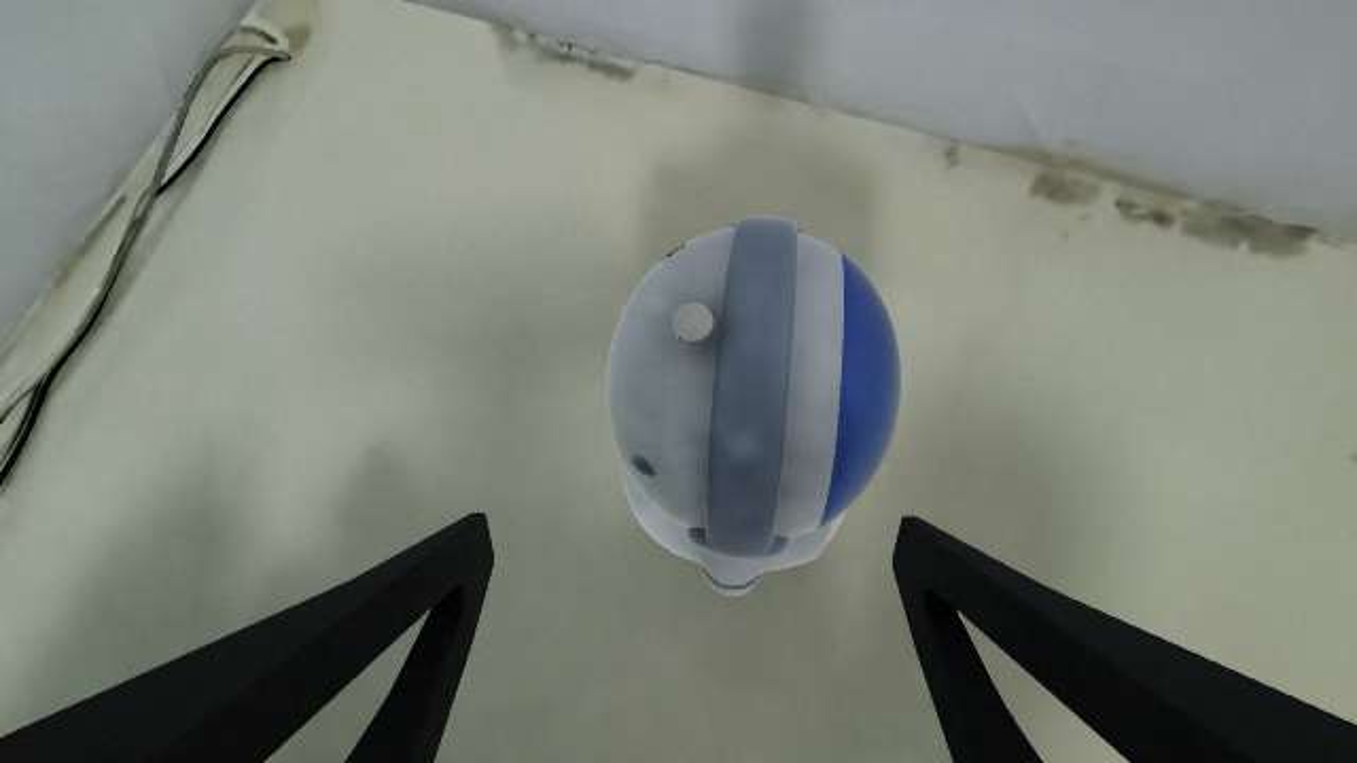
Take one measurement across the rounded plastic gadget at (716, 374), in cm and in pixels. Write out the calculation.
Actual size ≈ 8.1 cm
Endpoints: (625, 306), (867, 487)
Size in the image = sqrt((867 - 625)^2 + (487 - 306)^2) = 302 px
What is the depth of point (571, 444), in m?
0.314
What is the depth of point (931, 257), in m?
0.308
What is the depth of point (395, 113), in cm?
41.2
